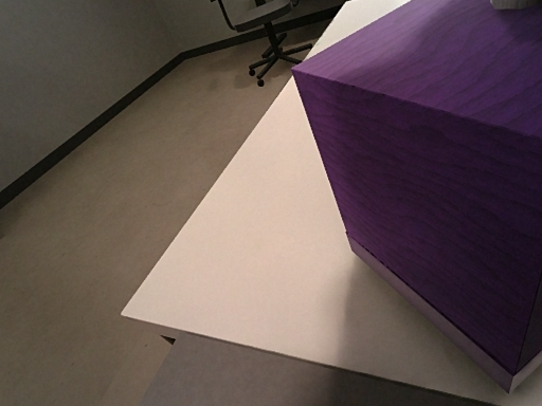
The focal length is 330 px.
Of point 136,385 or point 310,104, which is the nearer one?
point 310,104

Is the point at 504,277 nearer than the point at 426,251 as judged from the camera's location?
Yes

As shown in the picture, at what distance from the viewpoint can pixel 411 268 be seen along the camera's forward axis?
145mm

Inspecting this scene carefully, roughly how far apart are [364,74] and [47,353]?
171.2 cm

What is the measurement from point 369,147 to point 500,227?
51mm

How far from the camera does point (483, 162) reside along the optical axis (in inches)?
2.92

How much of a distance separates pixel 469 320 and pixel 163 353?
4.027 ft

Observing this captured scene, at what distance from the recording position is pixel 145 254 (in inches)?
64.42

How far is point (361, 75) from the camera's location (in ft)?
0.35

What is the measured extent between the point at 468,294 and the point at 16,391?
1707 mm

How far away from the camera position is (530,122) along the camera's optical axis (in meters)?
0.06

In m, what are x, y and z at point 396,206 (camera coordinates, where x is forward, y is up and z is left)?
(0.125, -0.001, -0.050)

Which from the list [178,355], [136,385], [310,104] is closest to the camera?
[310,104]

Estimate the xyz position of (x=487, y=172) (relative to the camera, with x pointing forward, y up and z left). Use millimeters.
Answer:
(75, 7, -52)

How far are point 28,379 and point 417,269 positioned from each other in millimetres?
1676

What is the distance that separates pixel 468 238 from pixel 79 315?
1.72 m

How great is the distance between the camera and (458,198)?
8.9 centimetres

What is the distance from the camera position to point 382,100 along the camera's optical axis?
0.312ft

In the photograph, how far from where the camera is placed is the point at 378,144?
0.11 meters

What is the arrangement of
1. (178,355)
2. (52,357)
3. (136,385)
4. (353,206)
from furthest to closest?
(52,357), (136,385), (178,355), (353,206)

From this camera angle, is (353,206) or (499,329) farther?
(353,206)

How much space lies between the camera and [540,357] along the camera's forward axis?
0.407 ft

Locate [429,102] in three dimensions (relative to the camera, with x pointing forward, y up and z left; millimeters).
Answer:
(81, 26, -41)
